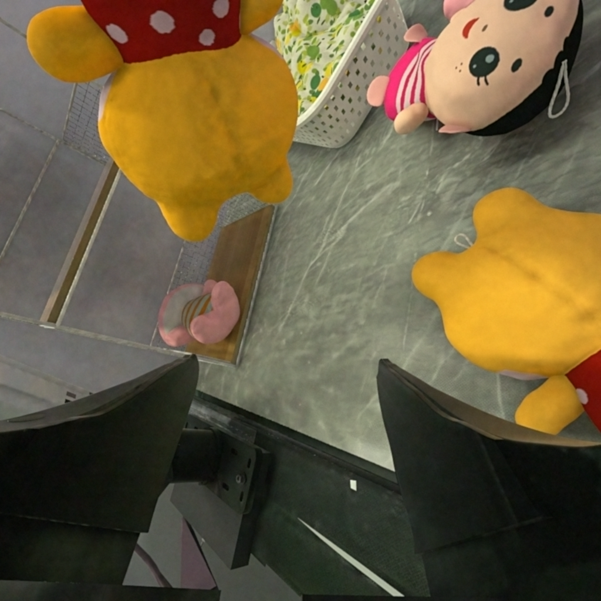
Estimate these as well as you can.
Query: The yellow stuffed toy seen at (x=225, y=130) — depth? Report lengths in mm. Number only.
Result: 161
Query: Point (x=145, y=134) — depth? Report lengths in mm. Number only.
Result: 158
Query: Point (x=80, y=66) — depth? Report lengths in mm. Number only.
Result: 146
Query: The doll stuffed toy seen at (x=496, y=44) — depth? Report lengths in mm. Number only.
Result: 231
Query: The pink stuffed toy seen at (x=214, y=309) — depth? Report lengths in mm. Number only.
Result: 477
Query: The white plastic basket seen at (x=345, y=132) — depth? Report lengths in mm. Number only.
Result: 453
